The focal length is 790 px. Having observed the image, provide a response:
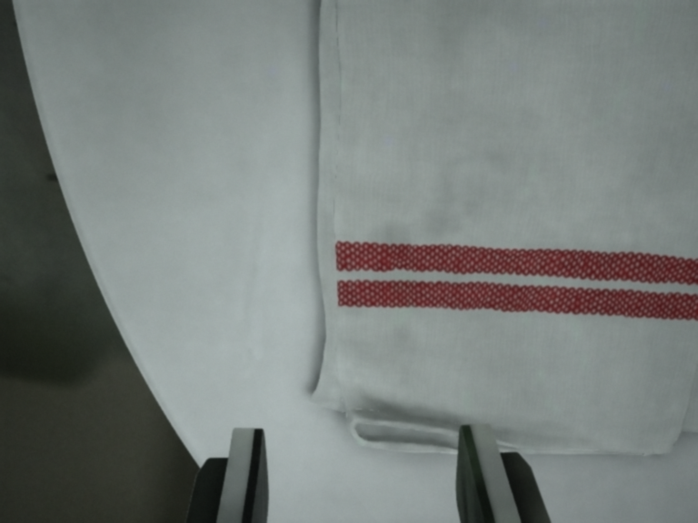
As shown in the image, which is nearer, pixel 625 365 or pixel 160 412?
pixel 625 365

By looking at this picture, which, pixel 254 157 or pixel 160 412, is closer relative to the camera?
pixel 254 157

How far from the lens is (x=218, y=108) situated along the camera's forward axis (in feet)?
0.879

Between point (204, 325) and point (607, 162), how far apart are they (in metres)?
0.158

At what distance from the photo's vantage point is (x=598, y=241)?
28.1 cm

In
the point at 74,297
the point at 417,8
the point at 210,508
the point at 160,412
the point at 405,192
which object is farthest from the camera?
the point at 160,412

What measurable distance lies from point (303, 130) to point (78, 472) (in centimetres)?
111.5

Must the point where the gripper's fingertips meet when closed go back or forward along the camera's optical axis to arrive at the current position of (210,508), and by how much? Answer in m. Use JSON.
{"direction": "back", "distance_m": 0.026}

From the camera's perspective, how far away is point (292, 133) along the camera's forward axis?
271 millimetres

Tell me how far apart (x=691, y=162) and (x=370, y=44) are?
0.117m

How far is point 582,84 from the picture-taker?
258 millimetres

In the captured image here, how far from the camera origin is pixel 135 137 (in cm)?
27.2

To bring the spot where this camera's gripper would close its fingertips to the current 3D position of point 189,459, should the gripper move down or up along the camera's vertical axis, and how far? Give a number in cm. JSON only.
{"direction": "down", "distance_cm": 26.7}

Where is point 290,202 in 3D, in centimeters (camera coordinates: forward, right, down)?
(28.1, -2.1, -2.1)

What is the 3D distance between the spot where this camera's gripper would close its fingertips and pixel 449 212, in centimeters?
12.0

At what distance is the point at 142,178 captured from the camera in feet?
0.912

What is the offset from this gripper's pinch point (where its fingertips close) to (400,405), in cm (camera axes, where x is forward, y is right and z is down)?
(13.0, 1.6, 1.4)

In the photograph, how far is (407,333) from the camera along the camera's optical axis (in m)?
0.295

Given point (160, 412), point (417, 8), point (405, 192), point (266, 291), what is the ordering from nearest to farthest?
point (417, 8) < point (405, 192) < point (266, 291) < point (160, 412)

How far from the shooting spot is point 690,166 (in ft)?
0.884

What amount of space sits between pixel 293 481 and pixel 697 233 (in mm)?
186

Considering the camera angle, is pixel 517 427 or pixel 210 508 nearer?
pixel 210 508

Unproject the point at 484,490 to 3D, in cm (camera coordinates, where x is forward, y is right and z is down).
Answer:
(15.0, 2.6, 4.4)

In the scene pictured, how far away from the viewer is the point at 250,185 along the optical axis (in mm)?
279

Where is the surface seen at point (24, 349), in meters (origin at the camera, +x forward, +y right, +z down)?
(1.149, -0.473, 0.128)

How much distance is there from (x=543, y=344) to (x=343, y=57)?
13.0 cm
